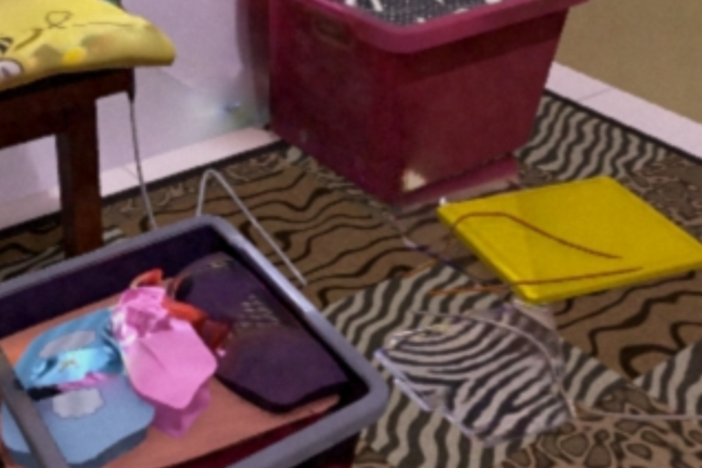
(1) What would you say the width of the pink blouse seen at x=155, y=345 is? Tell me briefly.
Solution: It's about 0.09 m across.
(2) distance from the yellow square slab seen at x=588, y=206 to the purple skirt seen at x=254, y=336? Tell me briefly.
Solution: Estimated: 0.94 m.
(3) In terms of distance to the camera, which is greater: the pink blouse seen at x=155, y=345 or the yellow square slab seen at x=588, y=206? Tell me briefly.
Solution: My answer is the yellow square slab.
